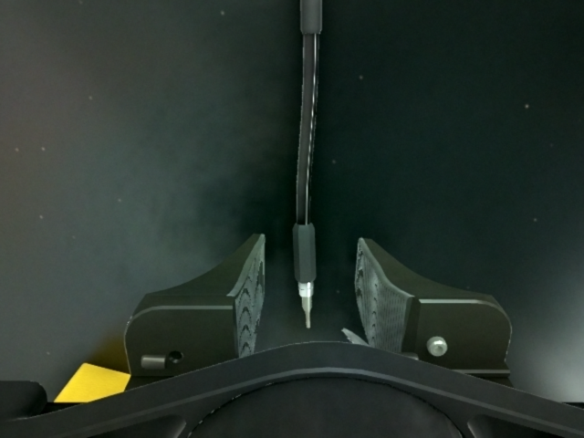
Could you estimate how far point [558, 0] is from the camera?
156 mm from the camera.
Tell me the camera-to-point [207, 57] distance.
I'd estimate 160 mm.
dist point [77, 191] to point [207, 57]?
73 mm or so.
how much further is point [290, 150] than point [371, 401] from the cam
Something like 99 mm.
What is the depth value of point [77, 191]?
Maybe 172 mm.
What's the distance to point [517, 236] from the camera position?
Roughly 179 mm from the viewpoint.
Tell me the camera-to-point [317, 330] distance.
Looks like 189 mm.
